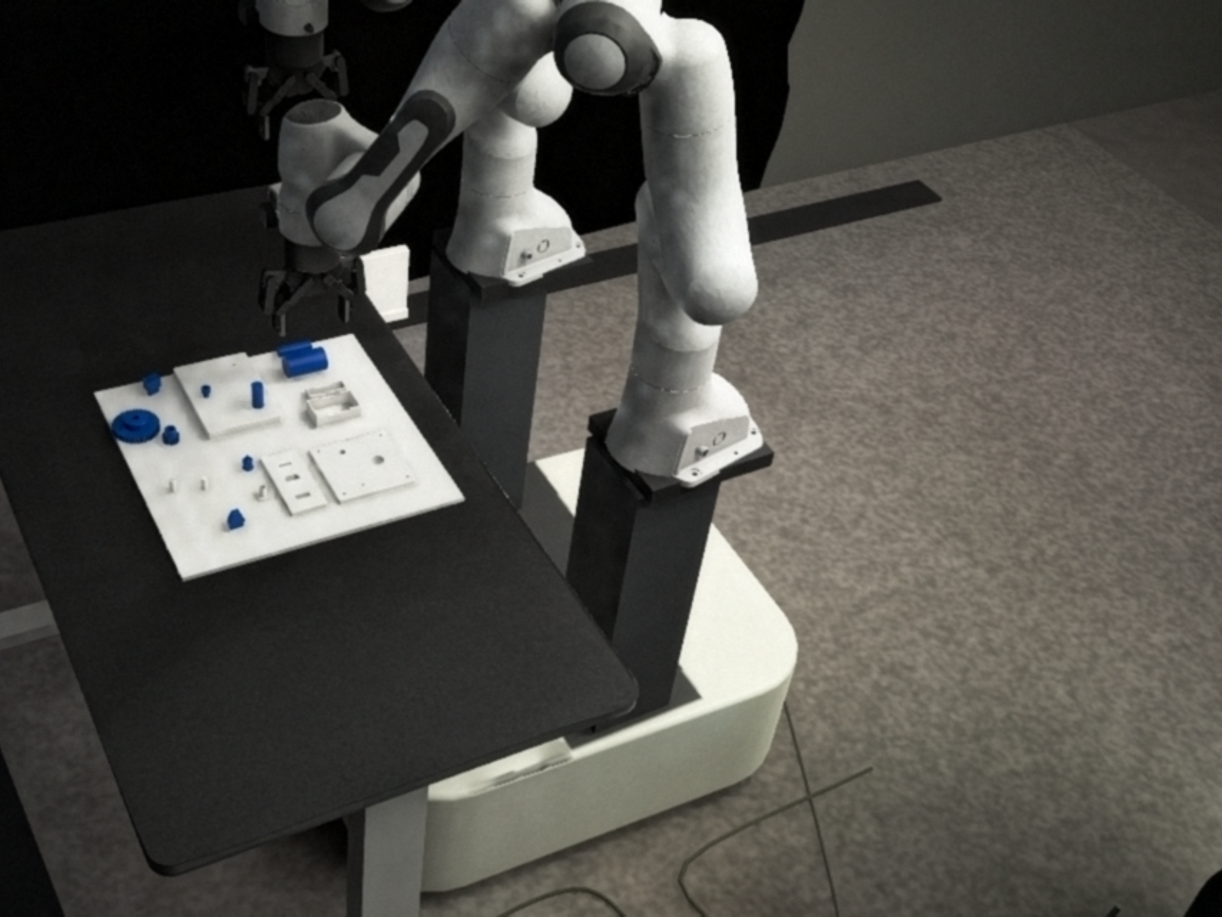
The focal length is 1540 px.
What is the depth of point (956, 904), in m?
2.600
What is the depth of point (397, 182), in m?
1.811
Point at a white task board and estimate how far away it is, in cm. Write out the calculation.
Position in the image: (308, 493)
Edge pixels: (137, 486), (405, 410)
Size in the image = sqrt((405 - 137)^2 + (486 - 410)^2) = 279 px
Physical size ≈ 38.2 cm
Distance = focal length * physical size / size in the image = 1540 * 38.2 / 279 = 210.9 cm
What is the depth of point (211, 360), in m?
2.178
